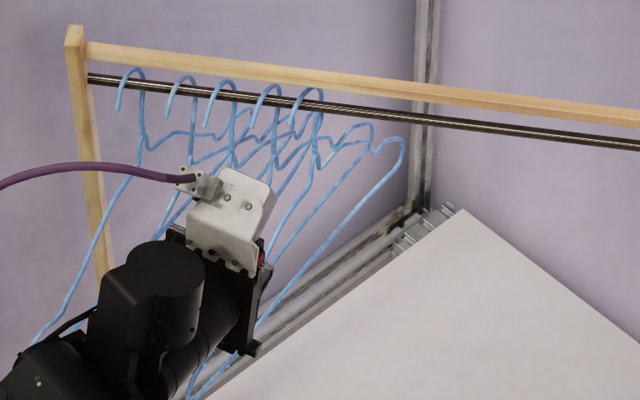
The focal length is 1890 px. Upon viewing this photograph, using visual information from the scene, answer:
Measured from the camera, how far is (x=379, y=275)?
81.99 inches

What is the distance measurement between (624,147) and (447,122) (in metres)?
0.138

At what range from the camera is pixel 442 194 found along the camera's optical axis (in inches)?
86.14

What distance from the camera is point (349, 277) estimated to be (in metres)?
2.127

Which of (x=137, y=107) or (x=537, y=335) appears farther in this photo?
(x=537, y=335)

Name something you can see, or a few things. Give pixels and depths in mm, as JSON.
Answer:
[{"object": "blue hanger", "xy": [189, 152], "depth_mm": 1555}, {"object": "wooden clothes rack", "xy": [112, 53], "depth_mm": 1463}]

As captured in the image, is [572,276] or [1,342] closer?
[1,342]

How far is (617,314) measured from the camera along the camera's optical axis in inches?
80.29

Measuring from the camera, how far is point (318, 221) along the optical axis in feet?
6.813

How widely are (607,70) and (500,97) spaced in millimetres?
415

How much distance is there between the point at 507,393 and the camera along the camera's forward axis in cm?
197.7

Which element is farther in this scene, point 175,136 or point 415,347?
point 415,347

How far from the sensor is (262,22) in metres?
1.789

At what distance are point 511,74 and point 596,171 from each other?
0.133m

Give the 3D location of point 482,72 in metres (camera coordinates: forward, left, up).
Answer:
(1.990, -0.171, 0.134)

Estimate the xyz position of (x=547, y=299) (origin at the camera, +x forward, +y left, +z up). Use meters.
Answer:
(2.059, -0.248, -0.109)

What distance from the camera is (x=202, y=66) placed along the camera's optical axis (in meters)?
1.456

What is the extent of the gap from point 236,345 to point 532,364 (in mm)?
634
